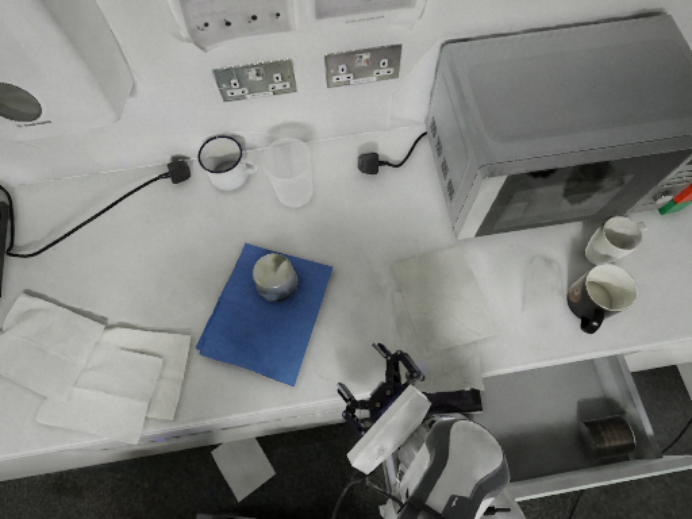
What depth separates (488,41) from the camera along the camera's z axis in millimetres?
848

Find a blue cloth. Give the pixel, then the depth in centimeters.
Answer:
[279,329], 91.3 centimeters

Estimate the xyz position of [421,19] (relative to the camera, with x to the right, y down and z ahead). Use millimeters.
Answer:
(131, -419, 819)

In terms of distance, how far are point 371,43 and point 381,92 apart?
5.23 inches

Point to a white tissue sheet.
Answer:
(441, 314)

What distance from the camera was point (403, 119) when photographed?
41.93 inches

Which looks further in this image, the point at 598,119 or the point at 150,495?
the point at 150,495

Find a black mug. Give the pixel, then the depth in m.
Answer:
[589,302], 0.844 m

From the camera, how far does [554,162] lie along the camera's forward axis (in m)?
0.750

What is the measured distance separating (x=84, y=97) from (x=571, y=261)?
0.920 metres

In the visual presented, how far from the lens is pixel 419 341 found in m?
0.899

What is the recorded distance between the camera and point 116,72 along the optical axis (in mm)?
753

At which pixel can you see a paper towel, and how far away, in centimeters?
[116,411], 86.4 centimeters

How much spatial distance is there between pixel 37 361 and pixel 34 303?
0.389ft

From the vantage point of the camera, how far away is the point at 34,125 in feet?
2.358

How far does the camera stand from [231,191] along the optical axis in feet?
3.408

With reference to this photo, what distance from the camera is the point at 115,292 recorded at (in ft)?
3.133

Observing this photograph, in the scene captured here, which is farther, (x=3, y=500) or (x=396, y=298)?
(x=3, y=500)

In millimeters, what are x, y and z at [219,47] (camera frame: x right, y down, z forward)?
(-217, -363, 806)

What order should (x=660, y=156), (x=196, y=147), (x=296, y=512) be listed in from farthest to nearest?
(x=296, y=512) > (x=196, y=147) > (x=660, y=156)

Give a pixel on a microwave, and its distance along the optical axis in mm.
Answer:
[531, 122], 779 mm

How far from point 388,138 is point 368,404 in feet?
2.011
